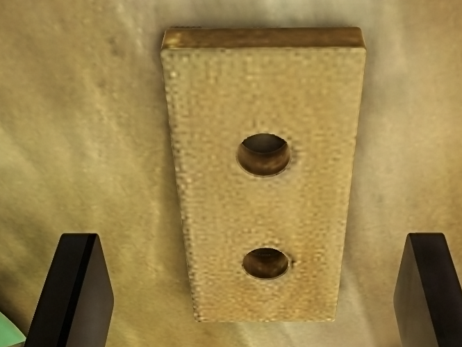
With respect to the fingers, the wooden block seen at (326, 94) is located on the right.
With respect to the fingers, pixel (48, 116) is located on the left.
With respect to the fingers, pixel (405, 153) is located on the right.
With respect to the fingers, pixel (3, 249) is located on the left.
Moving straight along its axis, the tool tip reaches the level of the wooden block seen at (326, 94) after 0.022 meters.
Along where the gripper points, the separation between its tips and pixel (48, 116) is 0.032 meters.
